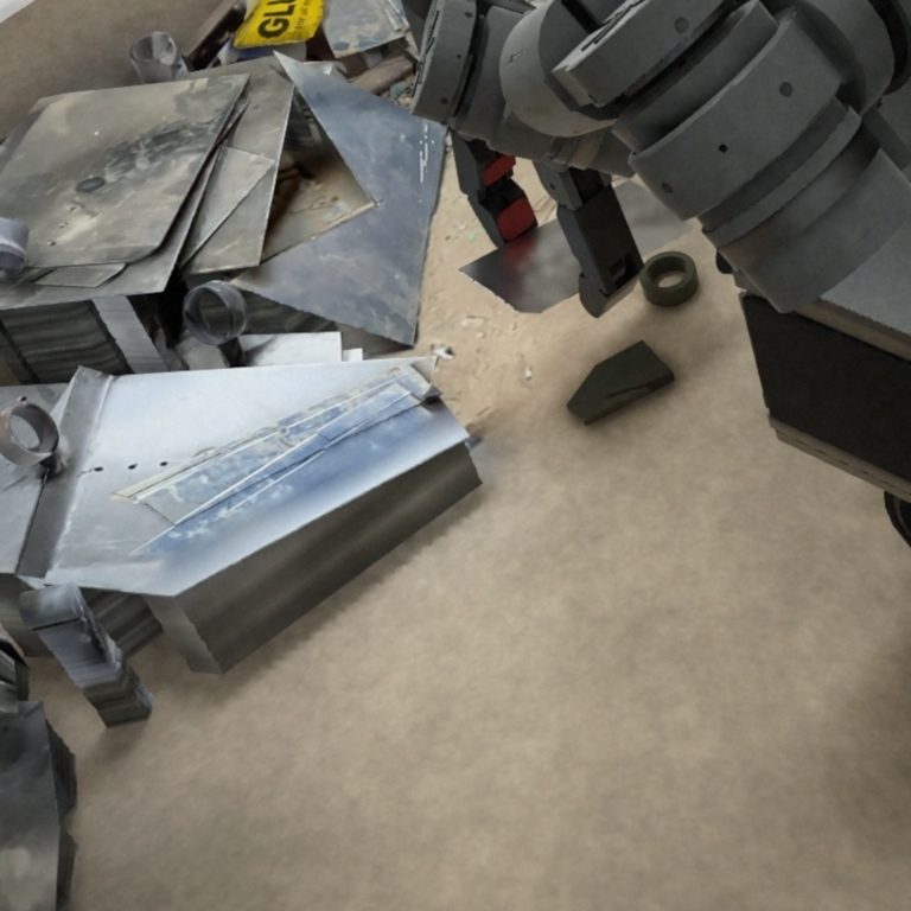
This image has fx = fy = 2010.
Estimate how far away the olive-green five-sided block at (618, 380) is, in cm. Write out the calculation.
True size ≈ 9.6 cm
Edges: (567, 408), (660, 359)
Apparent size = √((660 - 567)² + (408 - 359)²) = 105 px
Depth = focal length × true size / apparent size = 2010 × 9.6 / 105 = 183.8 cm
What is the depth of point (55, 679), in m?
1.790
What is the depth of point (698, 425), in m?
1.772
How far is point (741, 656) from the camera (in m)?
1.609
